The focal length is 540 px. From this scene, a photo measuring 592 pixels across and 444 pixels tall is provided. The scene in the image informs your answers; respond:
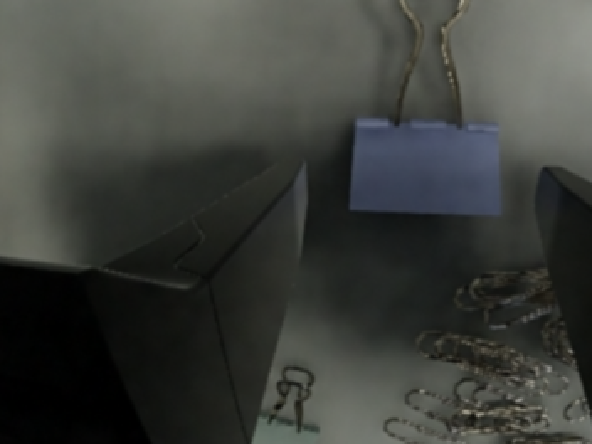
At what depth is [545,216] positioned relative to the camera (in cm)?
9.8

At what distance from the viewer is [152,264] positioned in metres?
0.07

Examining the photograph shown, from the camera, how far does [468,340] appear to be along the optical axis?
0.13 metres

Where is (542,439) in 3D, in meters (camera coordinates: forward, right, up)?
(0.136, 0.069, -0.065)

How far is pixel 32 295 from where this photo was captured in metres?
0.04

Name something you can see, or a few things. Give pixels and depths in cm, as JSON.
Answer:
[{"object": "large light blue binder clip", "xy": [380, 163], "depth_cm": 11.5}]

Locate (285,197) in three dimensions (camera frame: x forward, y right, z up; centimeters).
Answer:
(9.0, -0.2, 0.4)

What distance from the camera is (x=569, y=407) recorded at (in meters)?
0.13

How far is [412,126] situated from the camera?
114 mm

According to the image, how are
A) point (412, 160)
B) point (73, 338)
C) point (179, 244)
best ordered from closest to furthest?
point (73, 338) < point (179, 244) < point (412, 160)

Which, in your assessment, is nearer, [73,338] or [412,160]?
[73,338]

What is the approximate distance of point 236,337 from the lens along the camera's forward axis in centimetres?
7.4

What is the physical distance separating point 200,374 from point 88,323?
24mm

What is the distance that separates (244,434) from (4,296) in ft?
0.16

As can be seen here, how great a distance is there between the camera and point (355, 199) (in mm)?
113

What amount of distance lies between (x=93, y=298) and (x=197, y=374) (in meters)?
0.03

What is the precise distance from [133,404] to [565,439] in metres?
0.14
